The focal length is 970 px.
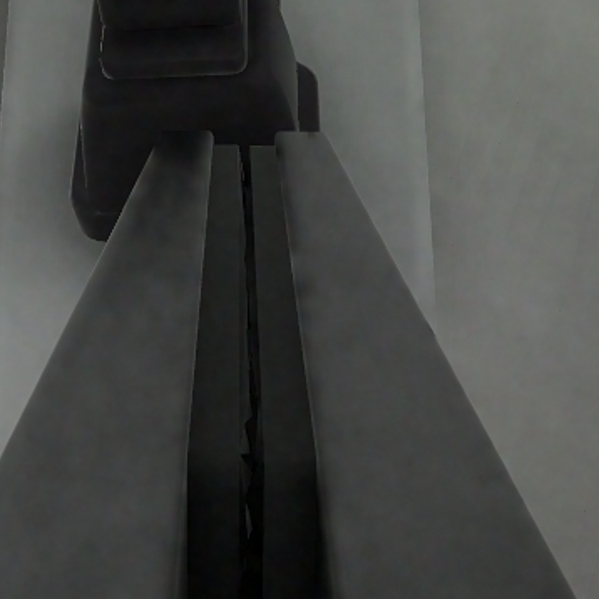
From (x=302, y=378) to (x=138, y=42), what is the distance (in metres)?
0.050

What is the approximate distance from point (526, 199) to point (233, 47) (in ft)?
0.234

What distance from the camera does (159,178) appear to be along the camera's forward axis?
64 mm

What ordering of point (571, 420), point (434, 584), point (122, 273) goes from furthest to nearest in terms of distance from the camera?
point (571, 420)
point (122, 273)
point (434, 584)

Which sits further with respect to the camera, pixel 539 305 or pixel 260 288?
pixel 539 305

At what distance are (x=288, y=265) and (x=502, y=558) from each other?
0.026 m

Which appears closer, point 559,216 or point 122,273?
point 122,273

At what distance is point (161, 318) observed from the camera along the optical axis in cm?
4.5

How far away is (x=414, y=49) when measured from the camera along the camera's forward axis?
0.114 metres

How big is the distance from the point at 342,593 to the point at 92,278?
0.025 meters

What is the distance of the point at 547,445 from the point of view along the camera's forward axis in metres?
0.132

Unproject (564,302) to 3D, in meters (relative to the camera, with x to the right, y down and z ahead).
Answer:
(0.037, 0.000, 0.138)

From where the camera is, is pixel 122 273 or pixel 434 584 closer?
pixel 434 584

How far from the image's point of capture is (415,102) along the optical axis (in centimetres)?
11.2

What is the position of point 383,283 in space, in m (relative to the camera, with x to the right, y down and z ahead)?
(0.004, -0.001, 0.049)

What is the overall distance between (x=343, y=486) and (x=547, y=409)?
4.15 inches

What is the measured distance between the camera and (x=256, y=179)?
0.066m

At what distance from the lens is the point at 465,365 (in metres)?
0.135

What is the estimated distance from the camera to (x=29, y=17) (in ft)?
0.365

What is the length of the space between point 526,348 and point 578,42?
4.9cm

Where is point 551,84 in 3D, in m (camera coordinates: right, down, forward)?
(0.038, -0.032, 0.147)

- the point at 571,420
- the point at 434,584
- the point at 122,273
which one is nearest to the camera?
the point at 434,584

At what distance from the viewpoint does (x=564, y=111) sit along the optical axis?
0.478 ft
